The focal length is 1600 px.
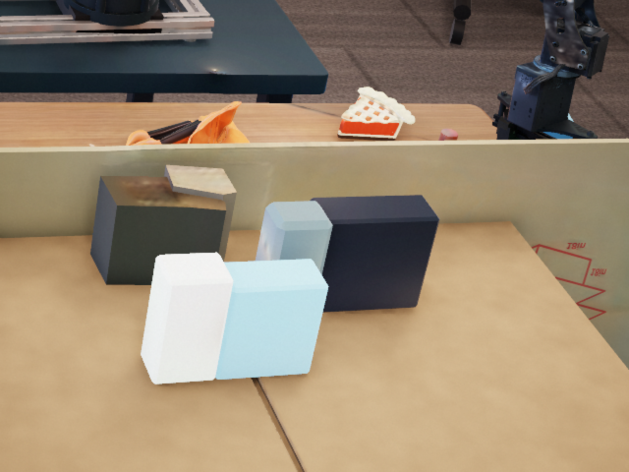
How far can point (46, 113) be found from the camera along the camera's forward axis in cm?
136.7

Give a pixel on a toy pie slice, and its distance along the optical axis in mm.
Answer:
(354,125), 1422 mm

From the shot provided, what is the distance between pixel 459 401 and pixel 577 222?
0.893 feet

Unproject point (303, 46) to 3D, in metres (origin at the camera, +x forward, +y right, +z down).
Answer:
(1.578, -0.011, -0.187)

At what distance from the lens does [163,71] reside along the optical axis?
1.476 metres

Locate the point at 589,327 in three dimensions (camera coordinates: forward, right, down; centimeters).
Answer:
(105.7, 18.2, 6.1)

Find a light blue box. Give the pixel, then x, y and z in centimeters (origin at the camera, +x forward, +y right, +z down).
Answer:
[264,321], at (92.0, -2.9, 4.9)

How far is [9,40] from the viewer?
146.0cm

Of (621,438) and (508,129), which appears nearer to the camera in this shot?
(621,438)

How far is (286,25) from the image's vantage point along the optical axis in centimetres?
161.5

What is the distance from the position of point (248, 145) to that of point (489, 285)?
19.1 cm

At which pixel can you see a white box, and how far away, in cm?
(182, 307), 89.4 cm

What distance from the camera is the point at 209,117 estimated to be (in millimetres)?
1302

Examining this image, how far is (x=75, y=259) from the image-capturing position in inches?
39.92

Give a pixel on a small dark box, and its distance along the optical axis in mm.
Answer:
[123,230], 977 mm

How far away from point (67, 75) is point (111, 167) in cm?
45.0

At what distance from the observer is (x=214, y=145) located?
3.383 feet

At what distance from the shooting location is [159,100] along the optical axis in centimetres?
307.3

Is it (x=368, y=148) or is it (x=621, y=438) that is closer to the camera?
(x=621, y=438)

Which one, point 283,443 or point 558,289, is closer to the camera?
point 283,443

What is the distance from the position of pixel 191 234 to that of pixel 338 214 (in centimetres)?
9.2
